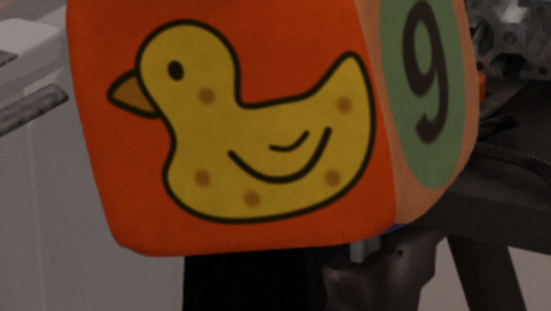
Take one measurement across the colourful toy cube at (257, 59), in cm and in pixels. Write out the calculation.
True span ≈ 10.5 cm
Opposite edges: (74, 96), (466, 18)
Span in the image = sqrt((466 - 74)^2 + (96 - 18)^2) = 400 px
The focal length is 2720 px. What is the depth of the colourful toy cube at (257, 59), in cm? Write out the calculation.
Depth = focal length * true span / span in the image = 2720 * 10.5 / 400 = 71.4 cm
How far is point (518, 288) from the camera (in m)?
1.292
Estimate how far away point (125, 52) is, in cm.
67.0
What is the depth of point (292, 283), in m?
1.339
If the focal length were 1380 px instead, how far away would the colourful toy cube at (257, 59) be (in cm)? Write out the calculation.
Depth = focal length * true span / span in the image = 1380 * 10.5 / 400 = 36.2 cm
